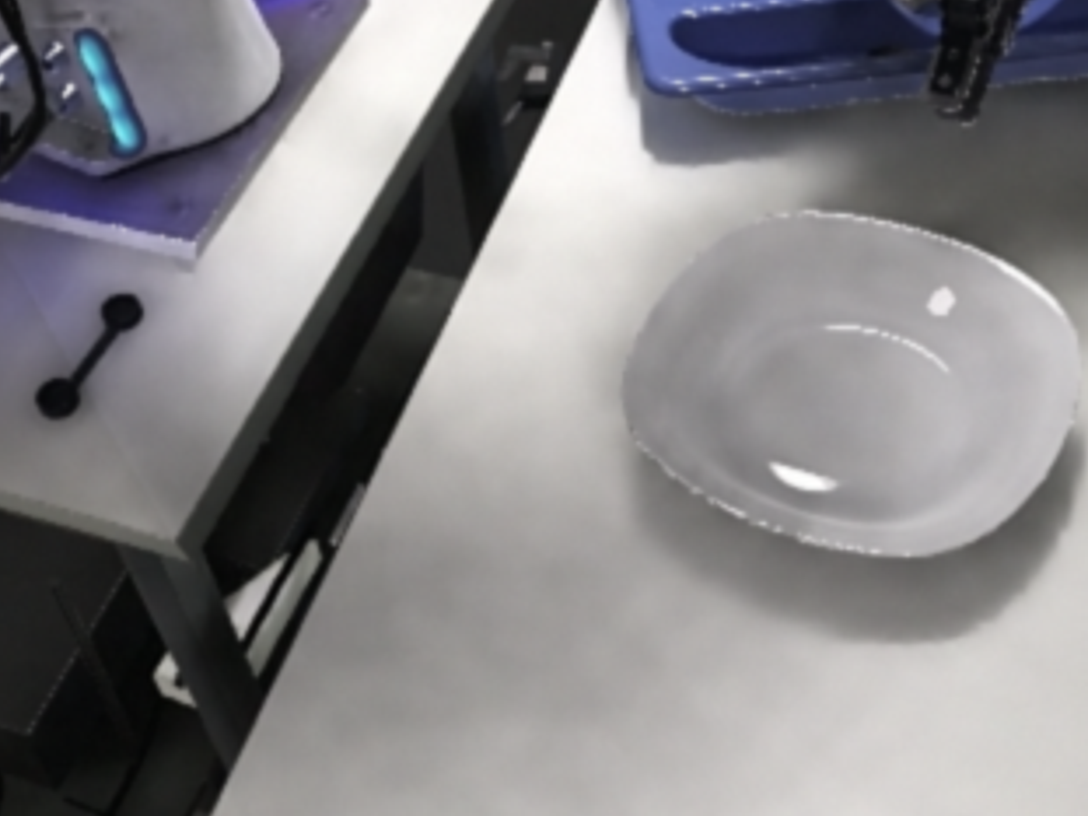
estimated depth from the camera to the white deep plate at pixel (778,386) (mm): 844
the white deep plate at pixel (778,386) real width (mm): 210
